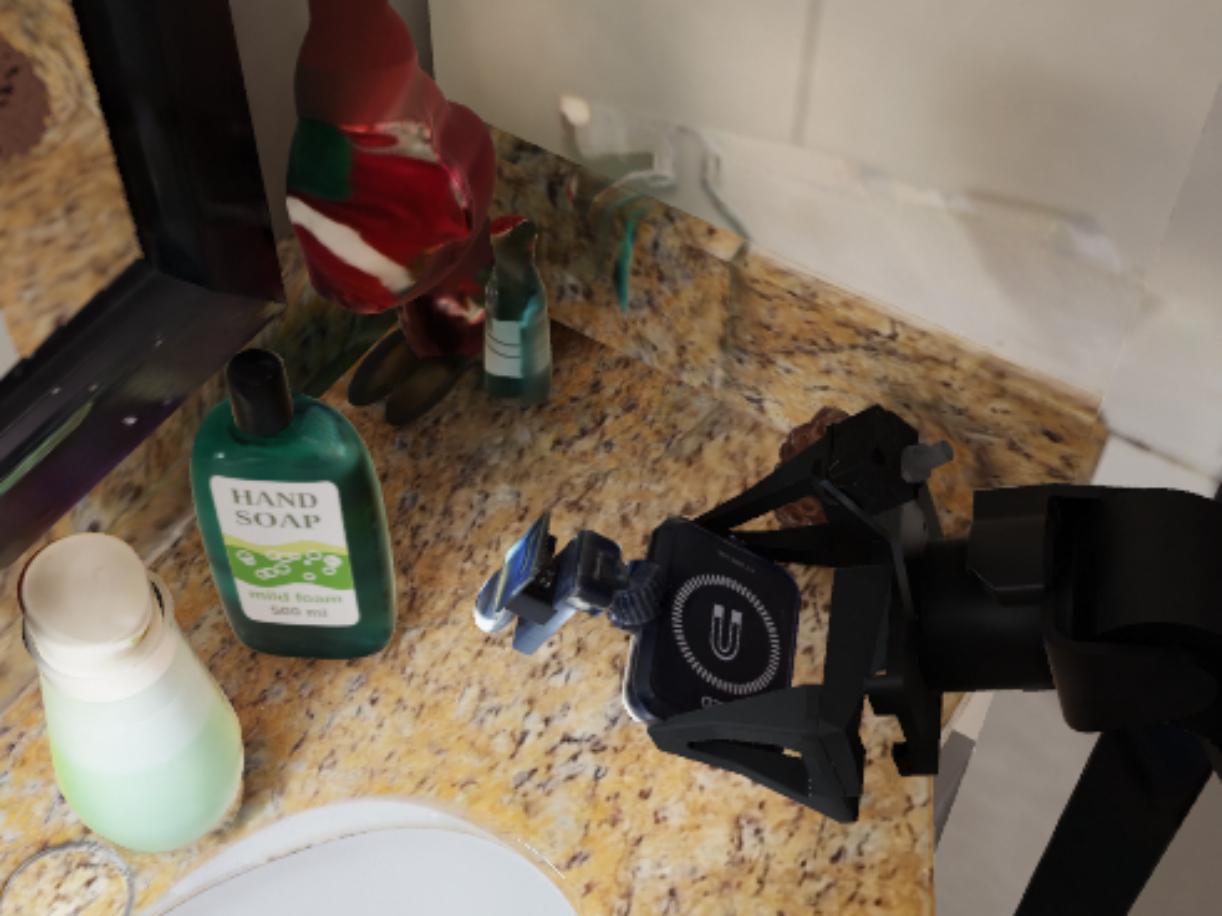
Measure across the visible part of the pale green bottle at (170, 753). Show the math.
Physical size: about 7.6 cm
Edge pixels: (62, 795), (240, 727)
Size in the image = sqrt((240 - 62)^2 + (795 - 727)^2) = 191 px
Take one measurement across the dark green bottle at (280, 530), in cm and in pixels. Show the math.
Physical size: about 8.0 cm
Edge pixels: (204, 543), (385, 513)
Size in the image = sqrt((385 - 204)^2 + (543 - 513)^2) = 183 px
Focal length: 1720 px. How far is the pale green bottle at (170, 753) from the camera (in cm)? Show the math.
Depth = focal length * physical size / size in the image = 1720 * 7.6 / 191 = 68.4 cm
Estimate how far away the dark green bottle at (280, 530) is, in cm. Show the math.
Depth = focal length * physical size / size in the image = 1720 * 8.0 / 183 = 75.2 cm
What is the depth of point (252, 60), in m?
0.75
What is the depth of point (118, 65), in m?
0.65
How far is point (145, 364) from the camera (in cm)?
72.9
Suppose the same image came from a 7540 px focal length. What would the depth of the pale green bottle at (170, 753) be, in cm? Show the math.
Depth = focal length * physical size / size in the image = 7540 * 7.6 / 191 = 300.0 cm
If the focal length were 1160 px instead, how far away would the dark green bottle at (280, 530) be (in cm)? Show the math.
Depth = focal length * physical size / size in the image = 1160 * 8.0 / 183 = 50.7 cm
